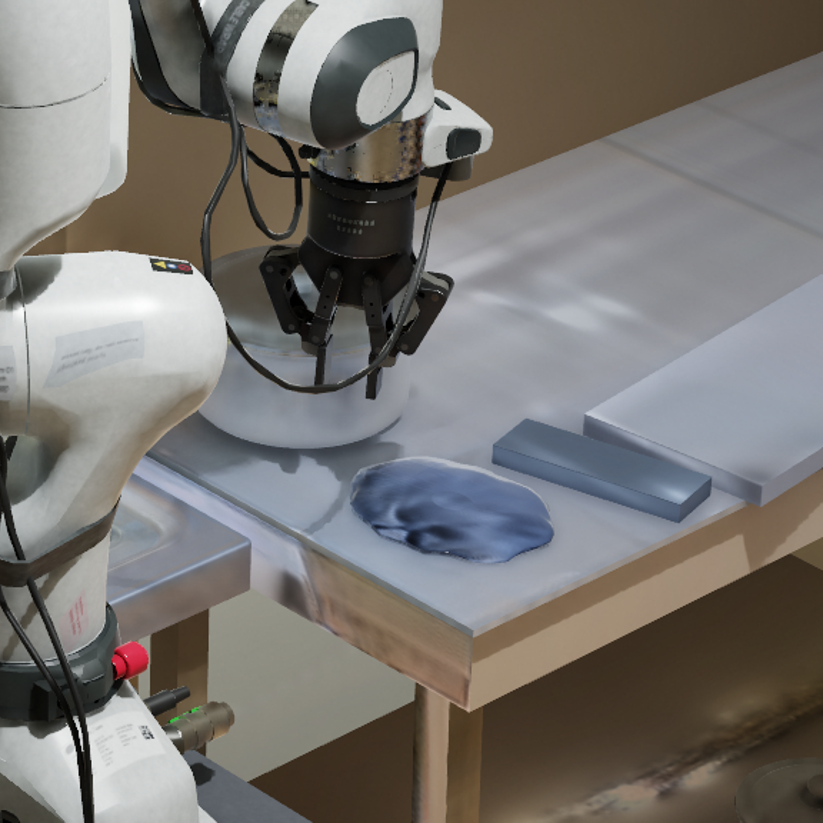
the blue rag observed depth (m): 3.2
